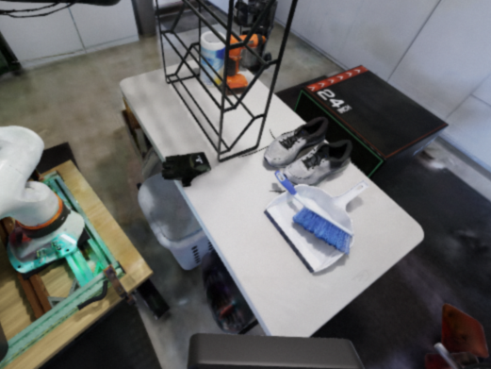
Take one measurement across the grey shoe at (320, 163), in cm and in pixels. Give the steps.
True size ≈ 10.4 cm
Edges: (312, 150), (327, 175)
Size in pixels = √((327 - 312)² + (175 - 150)²) = 29 px
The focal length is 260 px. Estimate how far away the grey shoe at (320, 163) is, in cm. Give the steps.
Distance = focal length · true size / size in pixels = 260 · 10.4 / 29 = 93.2 cm
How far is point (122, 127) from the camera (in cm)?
221.5
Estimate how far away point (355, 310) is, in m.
1.476
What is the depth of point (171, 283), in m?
1.515
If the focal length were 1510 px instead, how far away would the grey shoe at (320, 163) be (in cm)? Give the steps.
Distance = focal length · true size / size in pixels = 1510 · 10.4 / 29 = 541.5 cm
